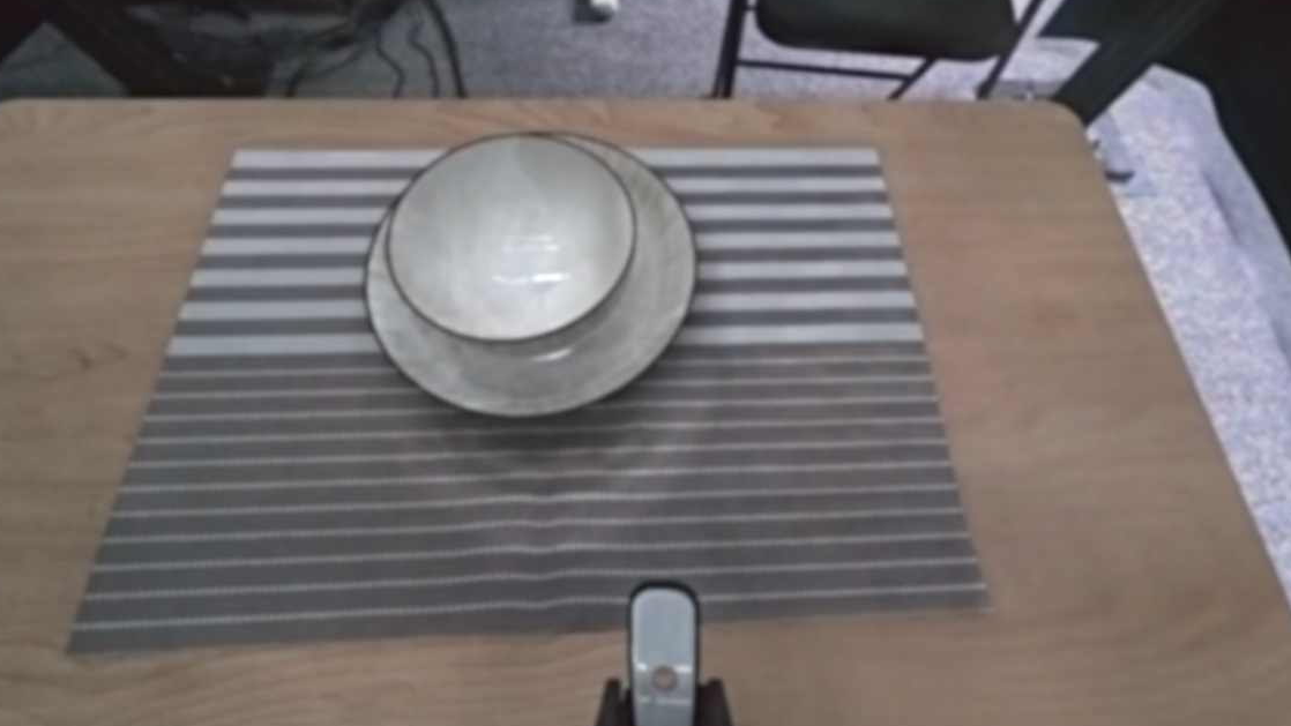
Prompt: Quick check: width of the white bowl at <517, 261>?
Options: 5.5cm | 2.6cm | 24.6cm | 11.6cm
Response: 11.6cm

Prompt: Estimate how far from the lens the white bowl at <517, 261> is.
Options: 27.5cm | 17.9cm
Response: 27.5cm

